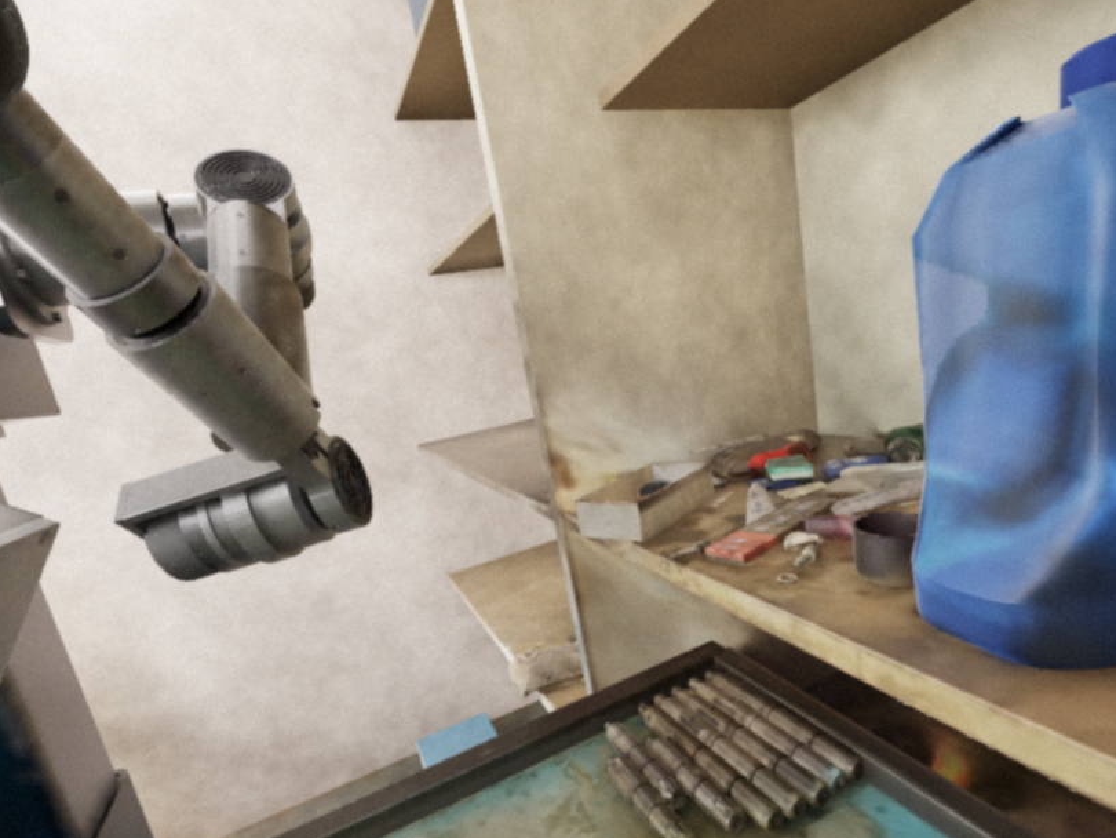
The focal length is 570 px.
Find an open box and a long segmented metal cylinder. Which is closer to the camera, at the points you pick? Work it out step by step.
Open box: pixel (677, 501), depth ≈ 61.5 cm
Long segmented metal cylinder: pixel (794, 724), depth ≈ 42.3 cm
Depths: 42.3 < 61.5
Closer: long segmented metal cylinder
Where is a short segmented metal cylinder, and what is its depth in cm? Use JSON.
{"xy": [671, 827], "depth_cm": 35.6}
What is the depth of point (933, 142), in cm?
64.9
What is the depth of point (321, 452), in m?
0.417
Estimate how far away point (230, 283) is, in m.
0.490
